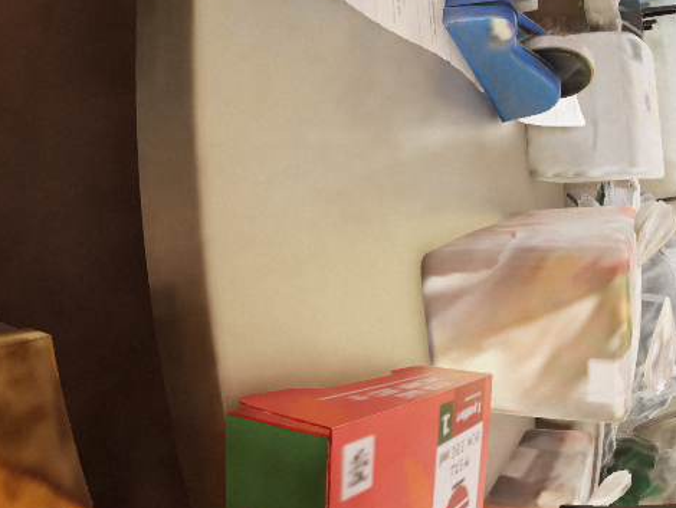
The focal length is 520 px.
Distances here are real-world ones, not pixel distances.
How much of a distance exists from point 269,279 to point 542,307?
0.17 metres

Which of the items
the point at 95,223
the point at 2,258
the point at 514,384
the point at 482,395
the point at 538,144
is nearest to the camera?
the point at 482,395

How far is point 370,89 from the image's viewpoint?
28.2cm

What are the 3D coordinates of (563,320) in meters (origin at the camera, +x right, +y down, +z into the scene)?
(0.130, 0.040, 0.283)

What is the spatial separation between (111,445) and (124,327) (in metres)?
0.20

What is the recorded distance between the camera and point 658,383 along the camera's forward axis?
281 millimetres

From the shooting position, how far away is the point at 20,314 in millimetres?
664

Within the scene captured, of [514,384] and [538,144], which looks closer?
[514,384]

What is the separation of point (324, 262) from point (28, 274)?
619 mm

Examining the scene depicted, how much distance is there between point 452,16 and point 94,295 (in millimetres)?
671

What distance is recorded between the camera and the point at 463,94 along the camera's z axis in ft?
1.33

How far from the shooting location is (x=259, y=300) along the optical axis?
21.0 centimetres

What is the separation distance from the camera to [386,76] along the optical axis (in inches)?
11.69

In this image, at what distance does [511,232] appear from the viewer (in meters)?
0.36

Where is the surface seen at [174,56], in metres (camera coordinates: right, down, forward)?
(-0.063, -0.074, 0.184)

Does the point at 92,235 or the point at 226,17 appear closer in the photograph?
the point at 226,17

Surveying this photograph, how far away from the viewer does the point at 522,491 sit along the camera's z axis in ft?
1.50

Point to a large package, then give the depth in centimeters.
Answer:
(555, 347), 28.9 centimeters
